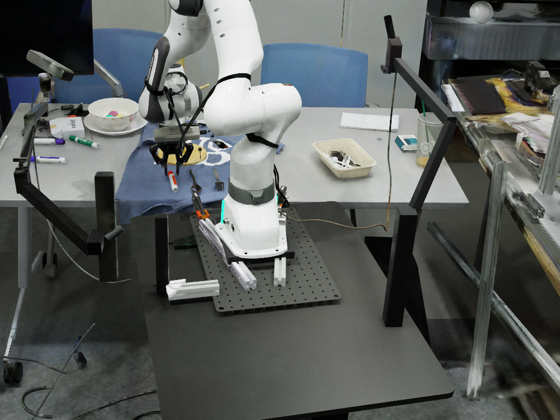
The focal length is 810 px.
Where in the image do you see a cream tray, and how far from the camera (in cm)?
(345, 145), 280.6 cm

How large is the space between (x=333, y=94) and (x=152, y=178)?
1.10 m

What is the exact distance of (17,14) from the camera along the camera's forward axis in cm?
274.3

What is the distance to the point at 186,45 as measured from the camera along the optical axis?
2.16 meters

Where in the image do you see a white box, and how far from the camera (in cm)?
(69, 128), 281.5 cm

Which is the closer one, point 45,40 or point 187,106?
point 187,106

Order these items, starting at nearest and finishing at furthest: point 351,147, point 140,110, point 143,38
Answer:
1. point 140,110
2. point 351,147
3. point 143,38

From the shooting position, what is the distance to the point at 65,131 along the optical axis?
9.190 ft

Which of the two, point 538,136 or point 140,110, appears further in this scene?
point 538,136

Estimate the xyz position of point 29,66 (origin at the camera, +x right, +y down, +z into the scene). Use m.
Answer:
(-0.875, -0.500, 2.849)

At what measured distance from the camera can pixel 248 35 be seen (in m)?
1.93

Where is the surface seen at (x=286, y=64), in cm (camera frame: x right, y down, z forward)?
(2.6, -60.8, 340.9)

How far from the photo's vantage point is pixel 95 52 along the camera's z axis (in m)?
3.46

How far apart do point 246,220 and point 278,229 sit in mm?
82

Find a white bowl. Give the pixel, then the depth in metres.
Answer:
(107, 123), 2.822 metres

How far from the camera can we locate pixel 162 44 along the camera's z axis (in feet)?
7.12

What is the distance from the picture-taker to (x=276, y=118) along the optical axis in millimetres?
1972

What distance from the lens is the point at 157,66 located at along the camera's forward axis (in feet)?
7.19

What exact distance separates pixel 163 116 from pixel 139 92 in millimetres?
1270

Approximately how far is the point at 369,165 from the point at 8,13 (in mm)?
1312
